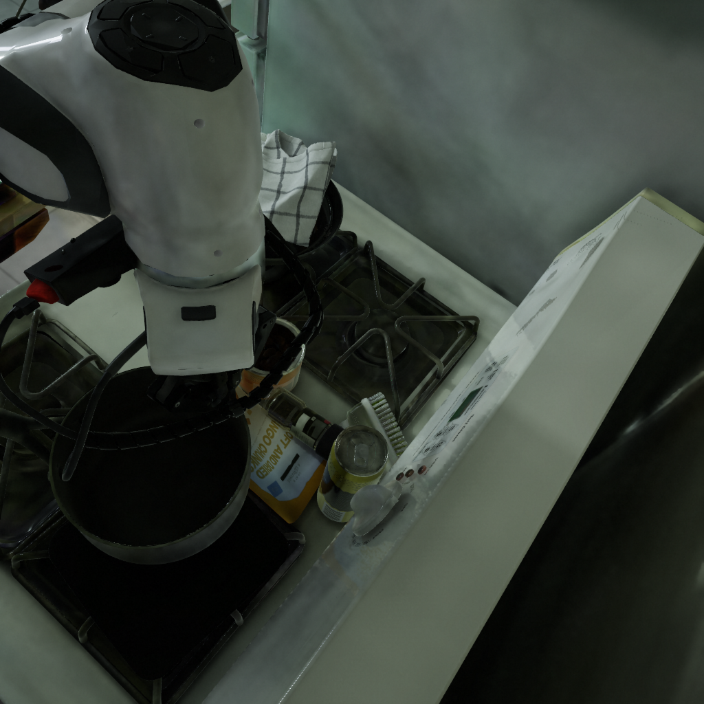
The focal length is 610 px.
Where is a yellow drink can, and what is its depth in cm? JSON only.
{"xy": [368, 451], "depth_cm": 59.1}
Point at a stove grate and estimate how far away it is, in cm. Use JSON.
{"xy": [442, 370], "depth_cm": 80.2}
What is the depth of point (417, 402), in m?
0.792
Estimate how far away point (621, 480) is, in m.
0.835
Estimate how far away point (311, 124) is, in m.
0.971
